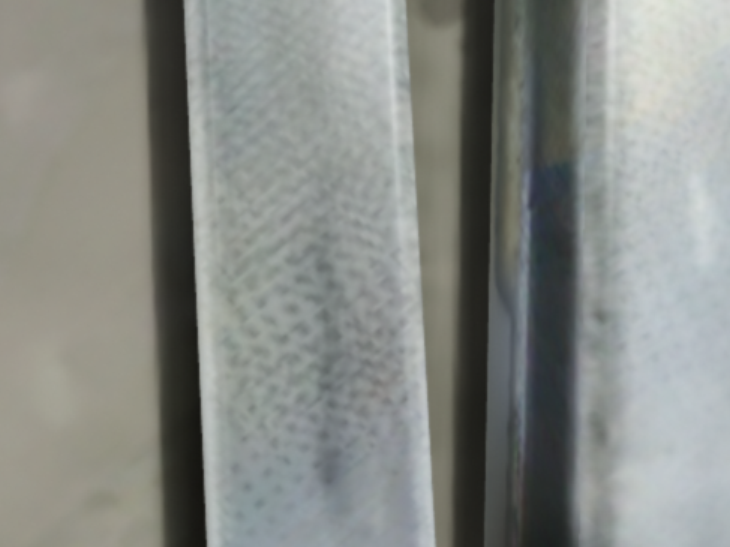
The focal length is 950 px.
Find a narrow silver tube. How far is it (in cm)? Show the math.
Pixel: (327, 306)
Opposite edges: (196, 294), (420, 284)
Apparent size = sqrt((420 - 196)**2 + (294 - 284)**2) = 224 px
Actual size ~ 2.3 cm
Depth = focal length * actual size / apparent size = 950 * 2.3 / 224 = 9.8 cm
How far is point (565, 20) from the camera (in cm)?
10.0
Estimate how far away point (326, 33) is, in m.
0.099
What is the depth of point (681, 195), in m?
0.095
